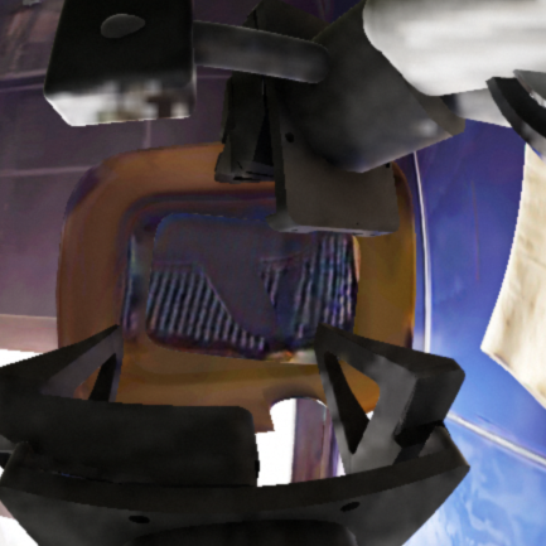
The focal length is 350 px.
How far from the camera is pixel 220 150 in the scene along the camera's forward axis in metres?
0.18

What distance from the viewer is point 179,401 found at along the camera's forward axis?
208 millimetres

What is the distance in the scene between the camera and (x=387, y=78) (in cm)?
8.6

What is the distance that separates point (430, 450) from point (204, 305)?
0.19 meters

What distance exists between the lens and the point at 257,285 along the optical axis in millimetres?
243

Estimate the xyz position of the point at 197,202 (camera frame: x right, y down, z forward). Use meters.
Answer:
(-0.057, -0.054, 0.260)

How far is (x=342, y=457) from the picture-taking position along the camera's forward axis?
13.1 cm

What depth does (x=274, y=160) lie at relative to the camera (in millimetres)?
118

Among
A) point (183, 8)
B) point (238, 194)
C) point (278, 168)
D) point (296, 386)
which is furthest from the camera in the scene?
point (238, 194)

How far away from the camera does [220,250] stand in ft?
0.79

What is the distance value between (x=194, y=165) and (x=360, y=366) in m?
0.14

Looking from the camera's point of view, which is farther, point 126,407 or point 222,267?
point 222,267

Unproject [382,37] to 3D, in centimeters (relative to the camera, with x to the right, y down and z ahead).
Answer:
(3.3, -6.1, 7.8)

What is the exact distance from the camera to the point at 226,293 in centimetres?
24.0

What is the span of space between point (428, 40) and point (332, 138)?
0.05 metres

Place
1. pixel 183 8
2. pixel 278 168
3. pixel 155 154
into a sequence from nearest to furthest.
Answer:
pixel 183 8
pixel 278 168
pixel 155 154

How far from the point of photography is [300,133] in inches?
4.70

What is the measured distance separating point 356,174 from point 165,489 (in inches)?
4.87

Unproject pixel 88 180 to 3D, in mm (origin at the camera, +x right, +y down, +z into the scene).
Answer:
(-99, -49, 167)

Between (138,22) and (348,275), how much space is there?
0.21 metres

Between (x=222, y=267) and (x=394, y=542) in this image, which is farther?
(x=222, y=267)

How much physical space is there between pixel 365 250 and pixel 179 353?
0.16 meters

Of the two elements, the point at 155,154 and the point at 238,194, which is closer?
the point at 155,154
